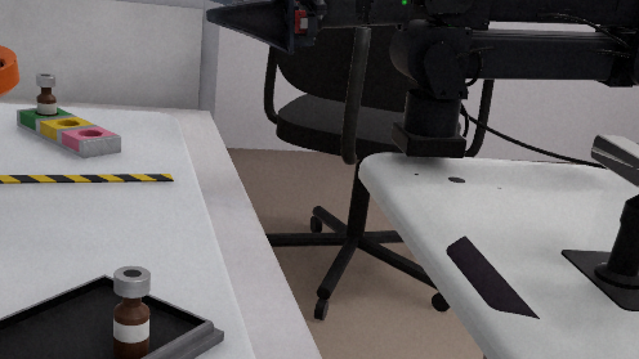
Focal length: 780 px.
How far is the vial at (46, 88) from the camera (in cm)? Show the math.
True span: about 3.5 cm
Edges: (46, 73), (46, 115)
Span in pixels = 115 - 73 = 42 px
Distance from the camera = focal length * true span / span in pixels = 780 * 3.5 / 42 = 65.0 cm
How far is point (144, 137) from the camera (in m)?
0.694
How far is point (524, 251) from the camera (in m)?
0.672
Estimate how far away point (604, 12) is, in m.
0.849
